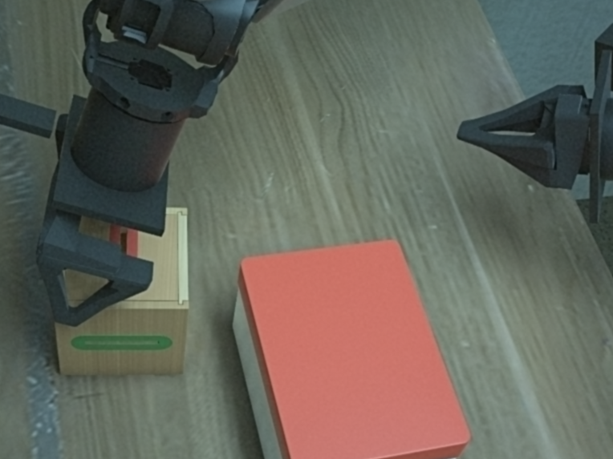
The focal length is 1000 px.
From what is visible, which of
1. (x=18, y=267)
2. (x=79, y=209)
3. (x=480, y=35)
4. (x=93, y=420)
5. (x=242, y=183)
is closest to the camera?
(x=79, y=209)

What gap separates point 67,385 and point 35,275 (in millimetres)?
96

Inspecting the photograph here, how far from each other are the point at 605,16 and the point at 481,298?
1.001 meters

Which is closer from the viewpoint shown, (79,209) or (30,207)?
(79,209)

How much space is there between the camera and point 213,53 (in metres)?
0.524

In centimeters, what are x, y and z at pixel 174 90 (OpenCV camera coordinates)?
(-7.4, -7.8, 56.3)

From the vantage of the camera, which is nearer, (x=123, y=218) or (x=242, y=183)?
(x=123, y=218)

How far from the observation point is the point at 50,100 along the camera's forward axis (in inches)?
33.44

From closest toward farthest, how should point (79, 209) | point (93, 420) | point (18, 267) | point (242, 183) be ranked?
point (79, 209) → point (93, 420) → point (18, 267) → point (242, 183)

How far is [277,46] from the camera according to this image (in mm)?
929

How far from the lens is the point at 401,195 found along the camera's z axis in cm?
84.0

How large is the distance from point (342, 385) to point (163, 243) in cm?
15.2

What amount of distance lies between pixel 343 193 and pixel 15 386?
0.305 metres

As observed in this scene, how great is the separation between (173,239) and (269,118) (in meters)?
0.231

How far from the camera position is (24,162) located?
0.805m

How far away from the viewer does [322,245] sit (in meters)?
0.796

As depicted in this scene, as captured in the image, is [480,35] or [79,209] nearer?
[79,209]

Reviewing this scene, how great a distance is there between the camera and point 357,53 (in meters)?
0.938

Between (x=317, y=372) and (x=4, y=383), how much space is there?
221 millimetres

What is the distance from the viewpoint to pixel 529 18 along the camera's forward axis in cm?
159.8

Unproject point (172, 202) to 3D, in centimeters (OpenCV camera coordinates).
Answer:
(-10.7, -2.2, 80.1)

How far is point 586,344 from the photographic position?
0.774 metres

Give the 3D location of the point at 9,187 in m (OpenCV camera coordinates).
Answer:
(-0.234, -0.033, 0.788)
